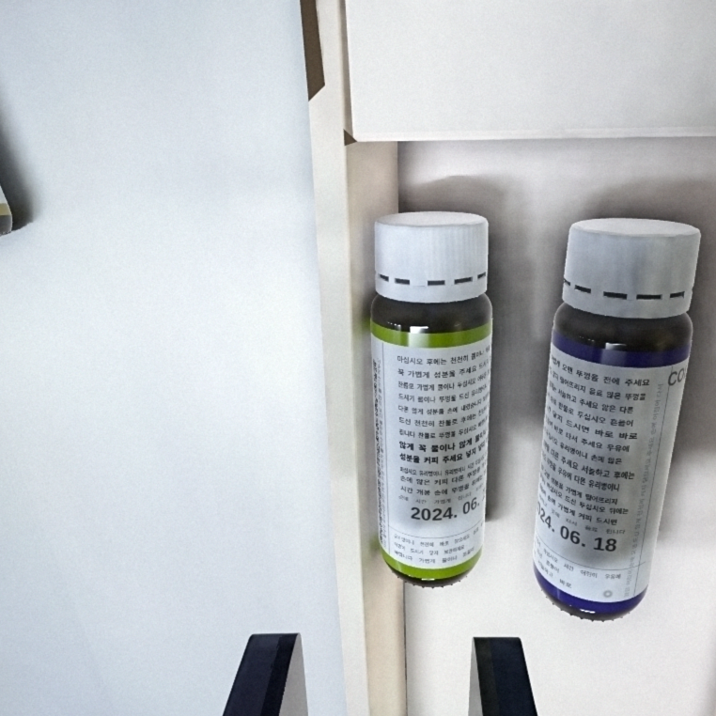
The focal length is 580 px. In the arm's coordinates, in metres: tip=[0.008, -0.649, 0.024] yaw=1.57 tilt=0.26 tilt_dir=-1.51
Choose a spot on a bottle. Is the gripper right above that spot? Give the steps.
Bottle: at (454, 399)
Where the gripper would land: (436, 536)
Offset right in the picture ≈ 0.003 m
Offset up in the picture ≈ 0.031 m
Picture right, in the arm's axes = (cos(yaw), sin(yaw)) = (cos(1.57), sin(1.57)) = (0.001, 1.000)
Picture up, in the arm's axes = (-sin(yaw), cos(yaw)) = (-1.000, 0.001)
Move = offset right * picture right + offset up * picture up = 0.003 * (0.001, 1.000) + 0.031 * (-1.000, 0.001) = (-0.031, 0.003) m
Goal = tip + move = (0.008, -0.649) + (-0.031, 0.003) = (-0.023, -0.646) m
Length of the move = sqrt((-0.031)^2 + 0.003^2) = 0.031 m
Lined up (within 0.02 m)? 0.031 >= 0.02, so no
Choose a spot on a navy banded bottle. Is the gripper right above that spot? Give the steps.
Navy banded bottle: at (587, 447)
Where the gripper would land: (436, 536)
Offset right in the picture ≈ 0.028 m
Offset up in the picture ≈ 0.025 m
Picture right, in the arm's axes = (cos(yaw), sin(yaw)) = (cos(1.57), sin(1.57)) = (0.001, 1.000)
Picture up, in the arm's axes = (-sin(yaw), cos(yaw)) = (-1.000, 0.001)
Move = offset right * picture right + offset up * picture up = 0.028 * (0.001, 1.000) + 0.025 * (-1.000, 0.001) = (-0.025, 0.028) m
Goal = tip + move = (0.008, -0.649) + (-0.025, 0.028) = (-0.017, -0.621) m
Length of the move = sqrt((-0.025)^2 + 0.028^2) = 0.038 m
Lined up (within 0.02 m)? 0.038 >= 0.02, so no
